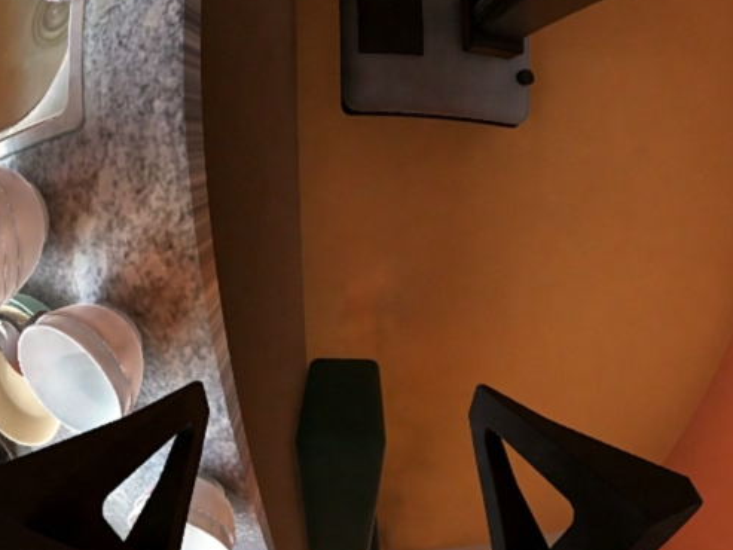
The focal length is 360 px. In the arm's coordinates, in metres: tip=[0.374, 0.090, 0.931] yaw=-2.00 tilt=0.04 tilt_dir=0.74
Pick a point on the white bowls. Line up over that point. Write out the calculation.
White bowls: at (61, 372)
Going straight down, the gripper lands at: (351, 170)
Gap right in the image ≈ -0.243 m
Gap up in the image ≈ -0.084 m
Image right, in the arm's axes = (cos(yaw), sin(yaw)) = (cos(-2.00), sin(-2.00)) = (-0.416, -0.909)
Image up, in the arm's axes = (-sin(yaw), cos(yaw)) = (0.909, -0.416)
Move = gap right × image right + gap up × image up = -0.243 × (-0.416, -0.909) + (-0.084) × (0.909, -0.416) = (0.025, 0.256) m
Target = tip + move = (0.374, 0.090) + (0.025, 0.256) = (0.399, 0.346) m
Length of the move = √(0.025² + 0.256²) = 0.257 m
Already lined up (within 0.02 m)? 0.257 ≥ 0.02, so no
